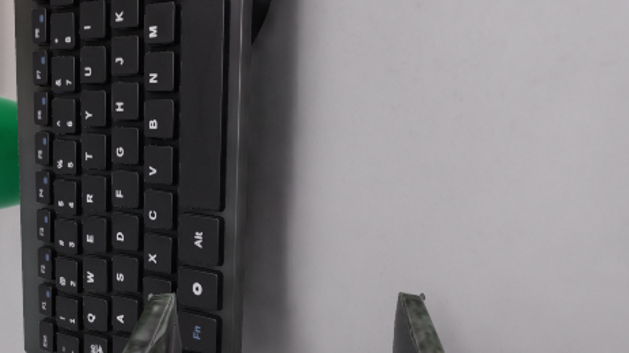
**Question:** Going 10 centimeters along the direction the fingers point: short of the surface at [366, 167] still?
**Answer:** no

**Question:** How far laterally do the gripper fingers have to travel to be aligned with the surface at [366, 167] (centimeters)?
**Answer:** About 3.2 centimeters right, I think.

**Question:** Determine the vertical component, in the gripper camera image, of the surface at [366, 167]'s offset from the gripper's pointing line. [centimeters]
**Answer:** Shift 1.9 centimeters up to line up.

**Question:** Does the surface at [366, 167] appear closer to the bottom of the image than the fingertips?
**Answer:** No.

